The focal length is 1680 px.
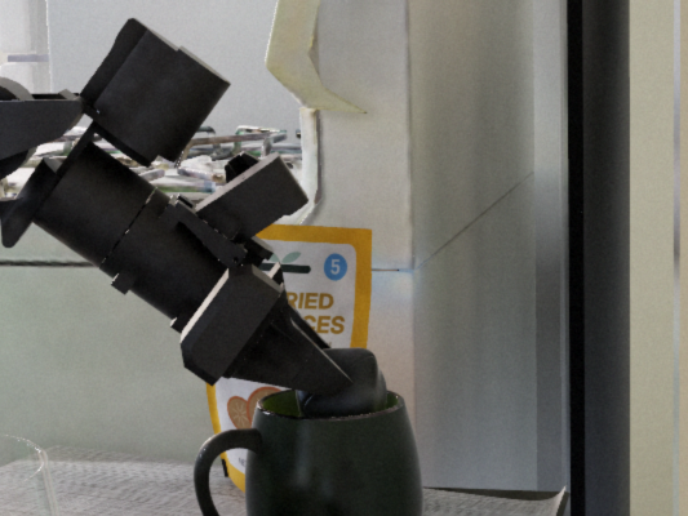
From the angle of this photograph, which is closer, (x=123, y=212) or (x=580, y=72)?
(x=123, y=212)

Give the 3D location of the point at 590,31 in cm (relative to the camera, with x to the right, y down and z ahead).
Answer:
(31.5, -28.9, 214.2)

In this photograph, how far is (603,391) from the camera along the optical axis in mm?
2350

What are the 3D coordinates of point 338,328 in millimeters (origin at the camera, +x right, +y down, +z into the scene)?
(-3, 47, 1129)

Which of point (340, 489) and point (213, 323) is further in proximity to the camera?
point (340, 489)

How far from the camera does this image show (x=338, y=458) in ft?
3.080

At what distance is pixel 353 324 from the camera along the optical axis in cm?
112.5

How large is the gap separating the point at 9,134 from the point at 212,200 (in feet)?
0.385

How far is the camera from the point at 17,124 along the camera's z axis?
0.910m

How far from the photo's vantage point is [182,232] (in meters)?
0.941

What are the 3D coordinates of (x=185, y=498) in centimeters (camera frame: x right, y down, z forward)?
(-11.1, 16.8, 117.3)

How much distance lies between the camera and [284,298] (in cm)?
91.5

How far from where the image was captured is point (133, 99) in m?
0.924

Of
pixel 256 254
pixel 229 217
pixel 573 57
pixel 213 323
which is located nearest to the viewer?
pixel 213 323

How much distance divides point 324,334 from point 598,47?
1.200 metres

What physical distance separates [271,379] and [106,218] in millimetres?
128

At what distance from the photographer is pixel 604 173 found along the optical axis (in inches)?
91.71

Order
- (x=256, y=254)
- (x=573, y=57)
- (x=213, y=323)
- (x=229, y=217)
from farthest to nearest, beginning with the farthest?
1. (x=573, y=57)
2. (x=256, y=254)
3. (x=229, y=217)
4. (x=213, y=323)

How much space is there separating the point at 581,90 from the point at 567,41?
0.206ft

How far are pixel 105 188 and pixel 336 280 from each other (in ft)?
0.781

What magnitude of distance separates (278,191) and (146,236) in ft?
0.254

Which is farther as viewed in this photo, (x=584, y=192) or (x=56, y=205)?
(x=584, y=192)

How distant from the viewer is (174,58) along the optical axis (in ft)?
3.018
